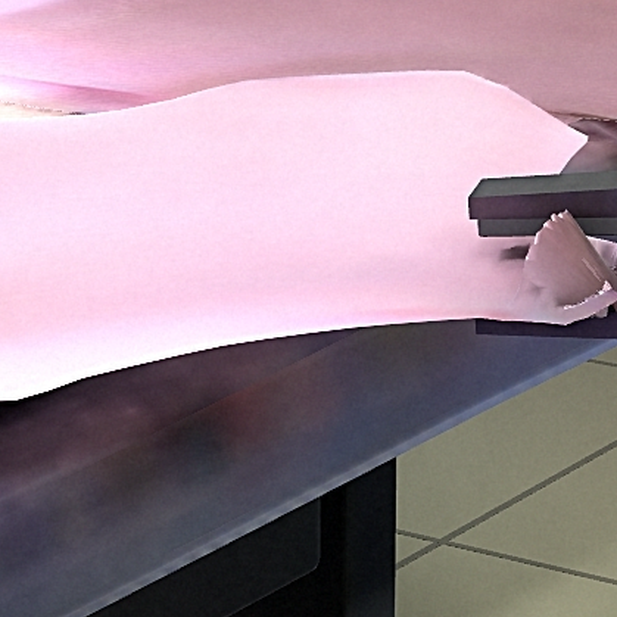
Q1. How far does the camera sit from the pink panel at column 162, row 267? Report lengths in cm.
A1. 47.6 cm

Q2. The pink panel at column 162, row 267 and the spot at pixel column 343, row 299: distance? Report lengths in cm.
A2. 3.7 cm

Q3. Using depth, how far is the spot at pixel column 318, row 124 from the spot at pixel column 270, row 94? Report lengths in cm.
A3. 1.8 cm

Q4. Let me know the depth of the spot at pixel column 270, row 94. Report lengths in cm.
A4. 57.3 cm

Q5. Work out how far the spot at pixel column 152, row 236 is from the camera's viewpoint. Report lengths in cm.
A5. 49.6 cm

Q6. is the spot at pixel column 343, row 299 closer than 100 cm to the camera
Write 1 for yes and 0 for no.
A6. 1

Q7. What's farther from the viewpoint: the spot at pixel column 318, row 124 or the spot at pixel column 81, row 16?
A7. the spot at pixel column 81, row 16

Q8. Estimate how far from the lens the spot at pixel column 283, row 567 is. Report lengths in cm.
A8. 103.5 cm

